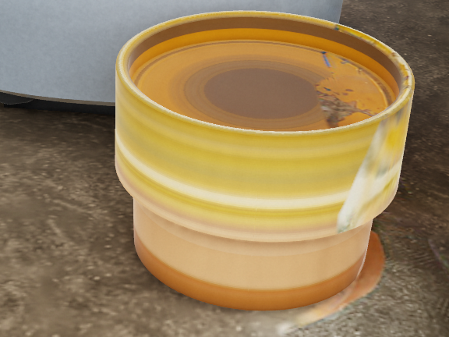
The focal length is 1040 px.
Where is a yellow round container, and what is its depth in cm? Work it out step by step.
Location: (205, 111)
Endpoints: (115, 160), (402, 160)
Apparent size = 402 − 115 = 287 px
Physical size ≈ 27.1 cm
Depth = focal length × physical size ÷ apparent size = 1040 × 27.1 ÷ 287 = 98.2 cm
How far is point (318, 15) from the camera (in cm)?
124.8
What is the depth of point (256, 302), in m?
1.006
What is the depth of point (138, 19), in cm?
117.7
